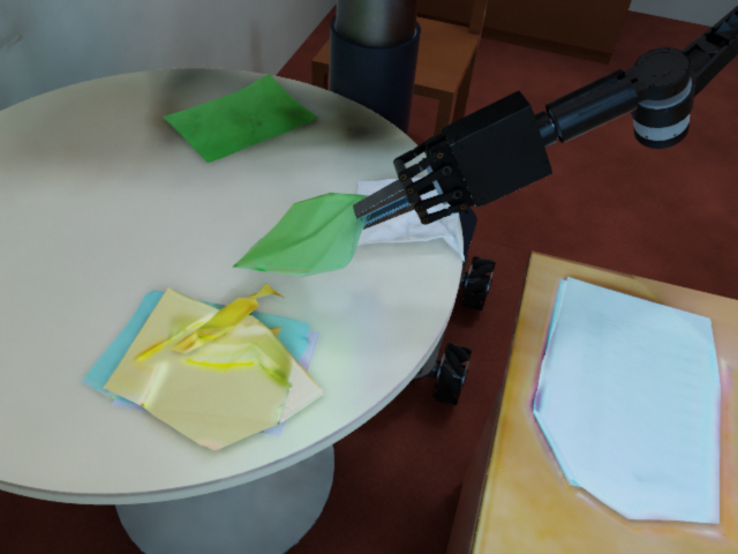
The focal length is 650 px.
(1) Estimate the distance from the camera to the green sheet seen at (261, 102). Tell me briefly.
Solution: It's roughly 44 inches from the lens.
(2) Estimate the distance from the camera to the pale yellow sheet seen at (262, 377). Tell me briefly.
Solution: It's roughly 29 inches from the lens.
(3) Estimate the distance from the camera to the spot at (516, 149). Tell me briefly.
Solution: It's roughly 28 inches from the lens.
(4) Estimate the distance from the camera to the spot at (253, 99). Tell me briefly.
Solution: It's roughly 44 inches from the lens.
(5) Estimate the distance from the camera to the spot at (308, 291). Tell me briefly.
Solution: It's roughly 33 inches from the lens.
